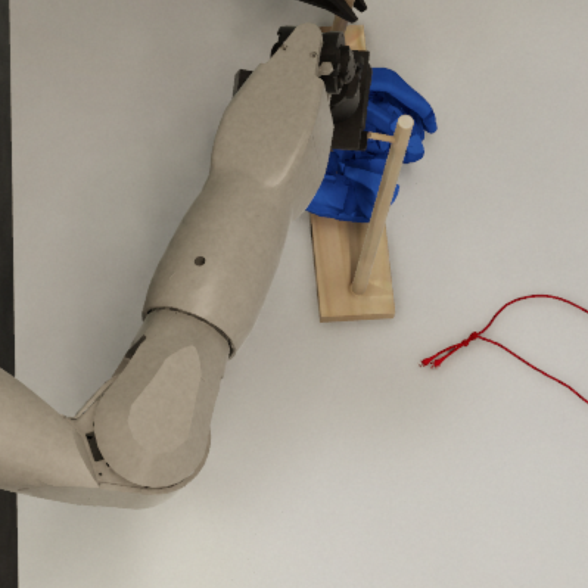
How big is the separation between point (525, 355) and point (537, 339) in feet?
0.07

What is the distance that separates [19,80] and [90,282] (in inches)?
9.68

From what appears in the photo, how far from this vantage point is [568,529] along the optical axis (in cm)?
305.5

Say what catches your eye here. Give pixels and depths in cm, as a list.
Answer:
- red cord [438,361]: 310.2 cm
- wooden rack [367,285]: 311.7 cm

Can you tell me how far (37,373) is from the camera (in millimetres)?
3071

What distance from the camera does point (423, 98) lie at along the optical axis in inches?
123.16

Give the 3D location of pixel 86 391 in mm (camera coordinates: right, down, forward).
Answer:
(-215, 101, 3068)

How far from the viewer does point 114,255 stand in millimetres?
3125

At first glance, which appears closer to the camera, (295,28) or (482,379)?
(295,28)

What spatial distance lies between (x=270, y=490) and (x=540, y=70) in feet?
1.87

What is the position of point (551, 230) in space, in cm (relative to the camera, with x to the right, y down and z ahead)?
(27.6, -6.8, 317.5)

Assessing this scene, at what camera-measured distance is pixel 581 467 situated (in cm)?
308.1

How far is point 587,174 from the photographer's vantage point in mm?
3202

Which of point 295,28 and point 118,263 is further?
point 118,263

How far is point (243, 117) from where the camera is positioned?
2.80 meters

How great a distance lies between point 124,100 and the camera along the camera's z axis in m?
3.19

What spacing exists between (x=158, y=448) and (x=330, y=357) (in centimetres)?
50.2
